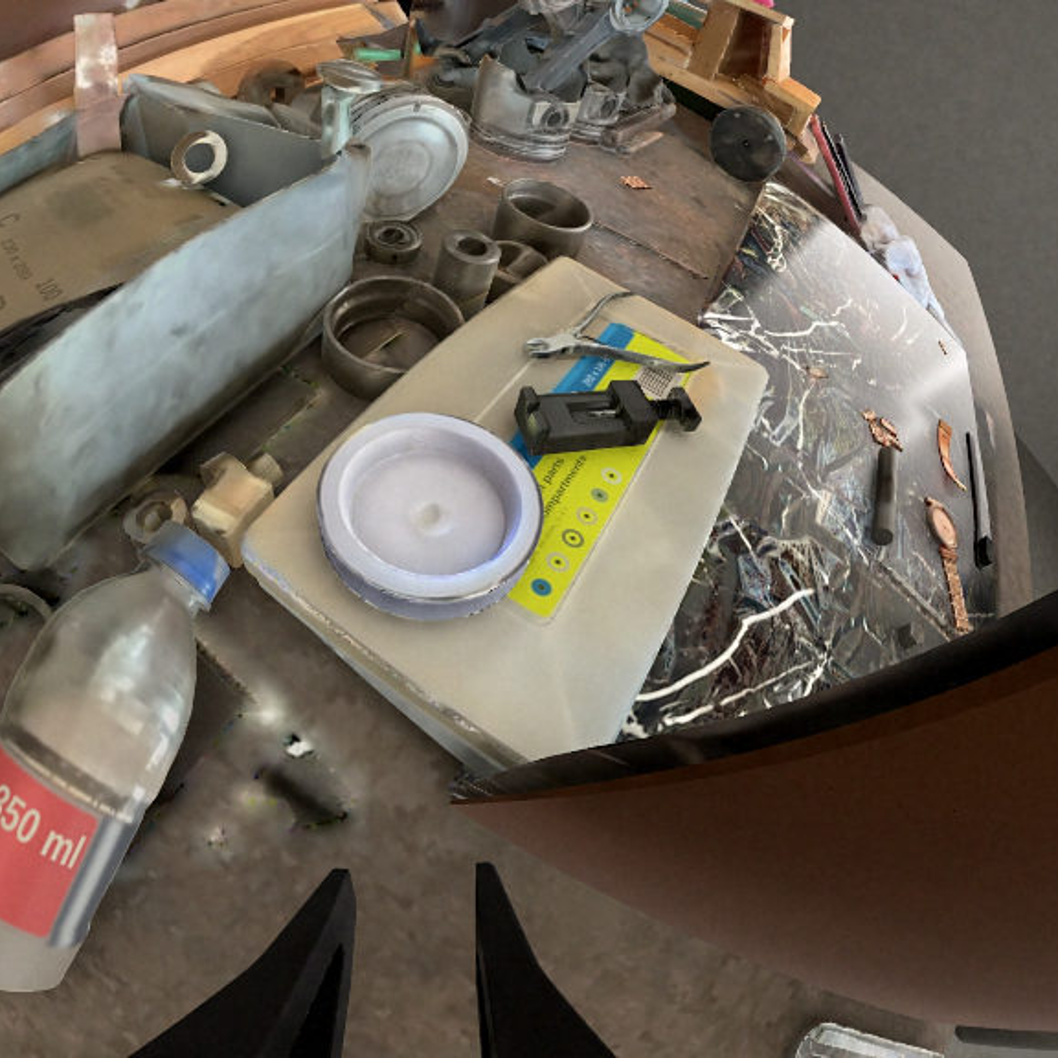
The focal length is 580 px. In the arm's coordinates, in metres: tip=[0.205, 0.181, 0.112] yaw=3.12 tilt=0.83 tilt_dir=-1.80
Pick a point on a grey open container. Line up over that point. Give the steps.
Grey open container: at (210, 298)
Where the gripper would land: (375, 846)
Offset right in the image ≈ -0.085 m
Offset up in the image ≈ 0.190 m
Image right, in the arm's axes = (cos(yaw), sin(yaw)) = (cos(3.12), sin(3.12)) = (-1.000, 0.022)
Image up, in the arm's axes = (-sin(yaw), cos(yaw)) = (-0.022, -1.000)
Move = offset right × image right + offset up × image up = -0.085 × (-1.000, 0.022) + 0.190 × (-0.022, -1.000) = (0.081, -0.192) m
Goal = tip + move = (0.205, 0.181) + (0.081, -0.192) = (0.286, -0.011) m
Length of the move = √(0.081² + (-0.192)²) = 0.208 m
Lined up before the move (within 0.02 m)? 0.208 ≥ 0.02, so no
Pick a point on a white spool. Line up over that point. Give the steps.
White spool: at (472, 531)
Where the gripper would land: (375, 846)
Offset right in the image ≈ 0.026 m
Offset up in the image ≈ 0.109 m
Image right, in the arm's axes = (cos(yaw), sin(yaw)) = (cos(3.12), sin(3.12)) = (-1.000, 0.022)
Image up, in the arm's axes = (-sin(yaw), cos(yaw)) = (-0.022, -1.000)
Move = offset right × image right + offset up × image up = 0.026 × (-1.000, 0.022) + 0.109 × (-0.022, -1.000) = (-0.028, -0.108) m
Goal = tip + move = (0.205, 0.181) + (-0.028, -0.108) = (0.177, 0.073) m
Length of the move = √((-0.028)² + (-0.108)²) = 0.112 m
Lined up before the move (within 0.02 m)? 0.112 ≥ 0.02, so no
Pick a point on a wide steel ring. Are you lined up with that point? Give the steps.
Wide steel ring: at (368, 303)
Where the gripper would land: (375, 846)
Offset right in the image ≈ -0.023 m
Offset up in the image ≈ 0.270 m
Image right, in the arm's axes = (cos(yaw), sin(yaw)) = (cos(3.12), sin(3.12)) = (-1.000, 0.022)
Image up, in the arm's axes = (-sin(yaw), cos(yaw)) = (-0.022, -1.000)
Move = offset right × image right + offset up × image up = -0.023 × (-1.000, 0.022) + 0.270 × (-0.022, -1.000) = (0.017, -0.271) m
Goal = tip + move = (0.205, 0.181) + (0.017, -0.271) = (0.222, -0.090) m
Length of the move = √(0.017² + (-0.271)²) = 0.272 m
Lined up (within 0.02 m)? 0.272 ≥ 0.02, so no
